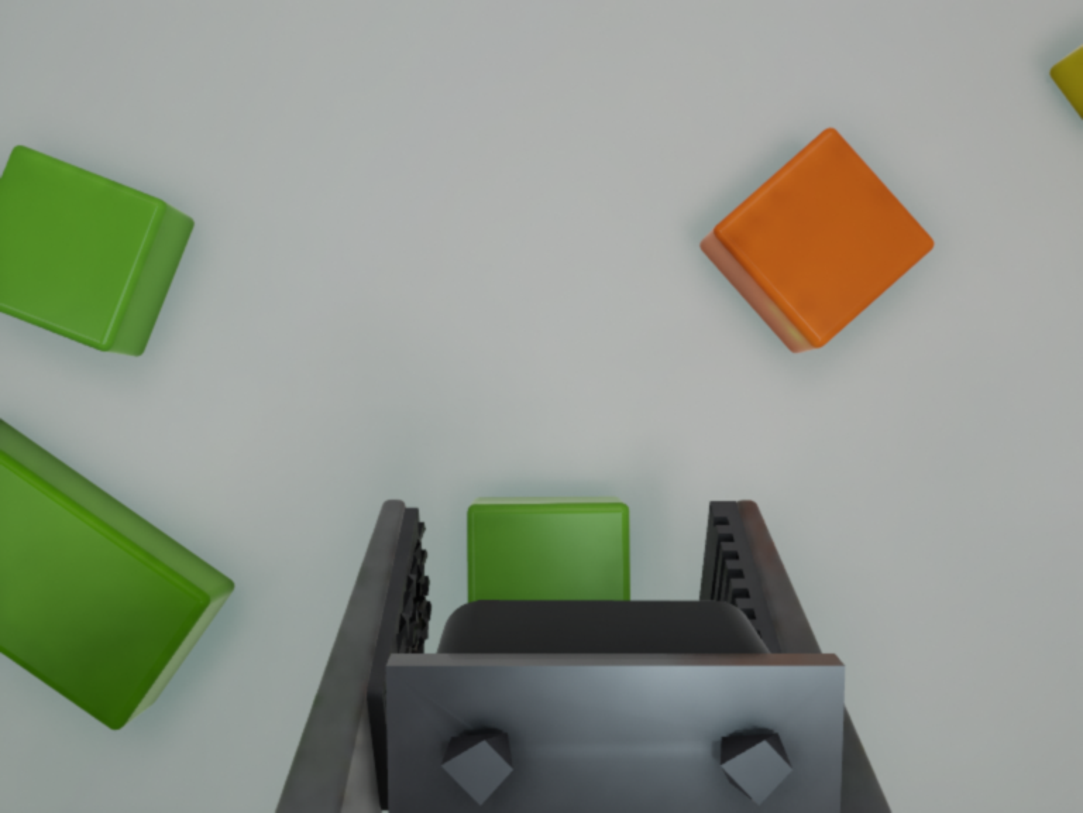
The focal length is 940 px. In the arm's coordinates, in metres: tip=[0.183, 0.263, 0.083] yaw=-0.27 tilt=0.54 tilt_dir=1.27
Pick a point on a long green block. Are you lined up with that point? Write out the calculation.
Long green block: at (106, 594)
Going straight down, the gripper lands at: (565, 548)
Offset right in the image ≈ -0.080 m
Offset up in the image ≈ -0.008 m
Image right, in the arm's axes = (cos(yaw), sin(yaw)) = (cos(-0.27), sin(-0.27)) = (0.964, -0.267)
Image up, in the arm's axes = (-sin(yaw), cos(yaw)) = (0.267, 0.964)
Move = offset right · image right + offset up · image up = -0.080 · (0.964, -0.267) + (-0.008) · (0.267, 0.964) = (-0.079, 0.014) m
Target = tip + move = (0.183, 0.263) + (-0.079, 0.014) = (0.104, 0.277) m
Length of the move = √((-0.079)² + 0.014²) = 0.080 m
Lined up (within 0.02 m)? 0.080 ≥ 0.02, so no
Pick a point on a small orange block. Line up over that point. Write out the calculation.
Small orange block: at (779, 235)
Going straight down, the gripper lands at: (565, 548)
Offset right in the image ≈ 0.038 m
Offset up in the image ≈ 0.055 m
Image right, in the arm's axes = (cos(yaw), sin(yaw)) = (cos(-0.27), sin(-0.27)) = (0.964, -0.267)
Image up, in the arm's axes = (-sin(yaw), cos(yaw)) = (0.267, 0.964)
Move = offset right · image right + offset up · image up = 0.038 · (0.964, -0.267) + 0.055 · (0.267, 0.964) = (0.051, 0.043) m
Target = tip + move = (0.183, 0.263) + (0.051, 0.043) = (0.234, 0.306) m
Length of the move = √(0.051² + 0.043²) = 0.067 m
Lined up already (within 0.02 m)? 0.067 ≥ 0.02, so no
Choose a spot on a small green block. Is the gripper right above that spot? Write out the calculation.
Small green block: at (90, 236)
Going straight down, the gripper lands at: (565, 548)
Offset right in the image ≈ -0.083 m
Offset up in the image ≈ 0.055 m
Image right, in the arm's axes = (cos(yaw), sin(yaw)) = (cos(-0.27), sin(-0.27)) = (0.964, -0.267)
Image up, in the arm's axes = (-sin(yaw), cos(yaw)) = (0.267, 0.964)
Move = offset right · image right + offset up · image up = -0.083 · (0.964, -0.267) + 0.055 · (0.267, 0.964) = (-0.065, 0.075) m
Target = tip + move = (0.183, 0.263) + (-0.065, 0.075) = (0.118, 0.338) m
Length of the move = √((-0.065)² + 0.075²) = 0.099 m
Lined up (within 0.02 m)? 0.099 ≥ 0.02, so no
